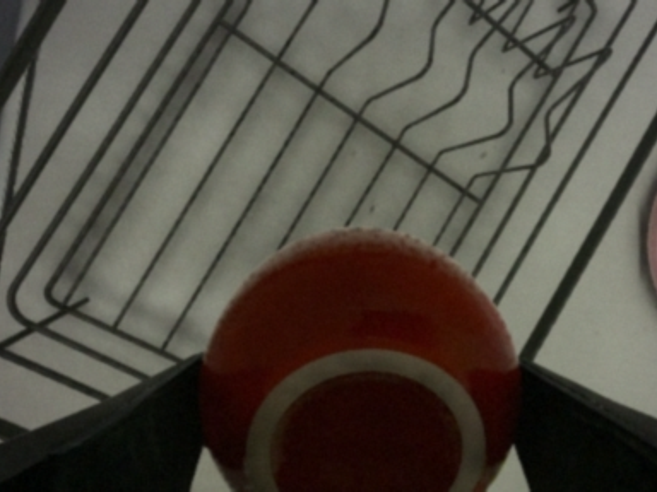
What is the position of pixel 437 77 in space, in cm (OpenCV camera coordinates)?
(8.1, -12.5, 30.4)

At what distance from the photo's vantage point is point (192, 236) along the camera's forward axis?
0.285 m

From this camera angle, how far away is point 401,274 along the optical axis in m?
0.089

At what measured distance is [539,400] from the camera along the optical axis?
92 mm

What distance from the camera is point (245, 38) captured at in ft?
0.833

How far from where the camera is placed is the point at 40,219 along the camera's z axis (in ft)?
0.887

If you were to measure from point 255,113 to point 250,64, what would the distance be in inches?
1.28

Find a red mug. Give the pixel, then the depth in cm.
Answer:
(339, 349), 8.2 cm

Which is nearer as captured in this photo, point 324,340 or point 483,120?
point 324,340

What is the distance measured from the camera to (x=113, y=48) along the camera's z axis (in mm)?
194

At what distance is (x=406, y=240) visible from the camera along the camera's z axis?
0.103 meters

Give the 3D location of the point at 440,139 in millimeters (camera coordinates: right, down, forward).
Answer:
(85, -81, 308)

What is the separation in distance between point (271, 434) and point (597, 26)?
15.51 inches

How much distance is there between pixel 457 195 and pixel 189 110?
0.200 metres

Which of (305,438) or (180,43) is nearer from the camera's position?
(305,438)

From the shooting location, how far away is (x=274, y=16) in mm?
282

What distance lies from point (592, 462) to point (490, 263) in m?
0.265

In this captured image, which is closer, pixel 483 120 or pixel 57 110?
pixel 57 110
